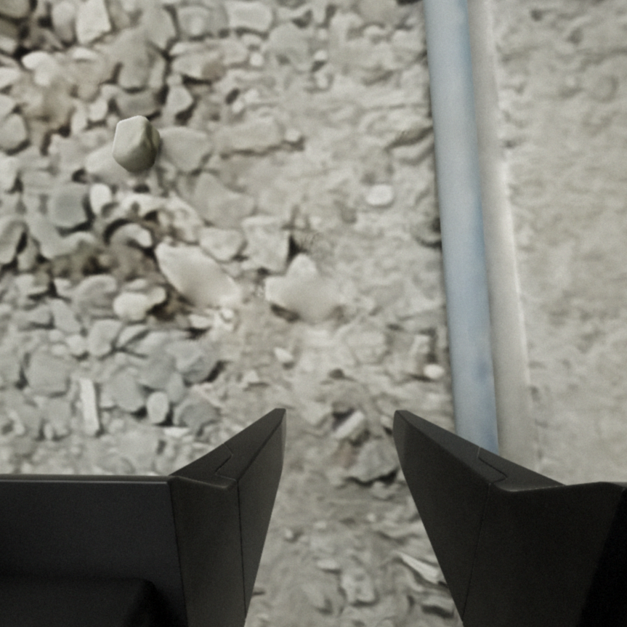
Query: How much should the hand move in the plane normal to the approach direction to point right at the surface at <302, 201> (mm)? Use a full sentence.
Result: It's 16 millimeters left and 93 millimeters up in the gripper's frame.
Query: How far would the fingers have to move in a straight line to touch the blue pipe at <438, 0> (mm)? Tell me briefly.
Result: I estimate 197 millimeters.
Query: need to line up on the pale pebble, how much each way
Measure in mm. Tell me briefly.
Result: The move is 111 millimeters left and 119 millimeters up.
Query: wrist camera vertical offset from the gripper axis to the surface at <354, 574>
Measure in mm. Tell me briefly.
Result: A correction of 116 millimeters down.
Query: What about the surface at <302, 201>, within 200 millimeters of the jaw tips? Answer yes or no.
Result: yes
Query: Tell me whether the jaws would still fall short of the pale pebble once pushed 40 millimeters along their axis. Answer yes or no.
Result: yes
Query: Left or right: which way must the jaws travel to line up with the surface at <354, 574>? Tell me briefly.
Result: The answer is right.
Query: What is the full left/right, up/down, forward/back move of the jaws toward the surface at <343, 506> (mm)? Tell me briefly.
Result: Should be 8 millimeters right, 81 millimeters down and 46 millimeters forward.
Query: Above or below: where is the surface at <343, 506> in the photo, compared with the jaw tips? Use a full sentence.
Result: In the photo, the surface at <343, 506> is below the jaw tips.
